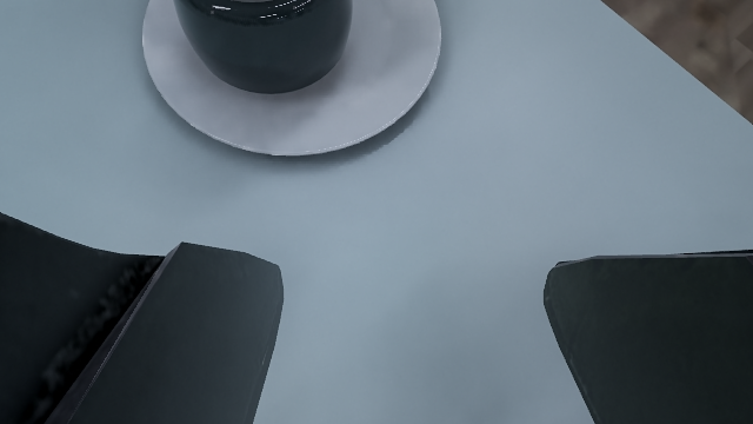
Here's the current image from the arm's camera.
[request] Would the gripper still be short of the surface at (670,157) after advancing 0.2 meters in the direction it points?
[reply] No
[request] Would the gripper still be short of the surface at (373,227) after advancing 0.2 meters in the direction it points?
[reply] No
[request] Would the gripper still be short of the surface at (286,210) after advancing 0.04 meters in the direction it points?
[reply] Yes
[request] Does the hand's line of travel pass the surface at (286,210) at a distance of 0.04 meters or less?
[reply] No
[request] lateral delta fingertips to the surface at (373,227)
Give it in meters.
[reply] 0.009 to the left
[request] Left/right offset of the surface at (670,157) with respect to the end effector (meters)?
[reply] 0.126 to the right
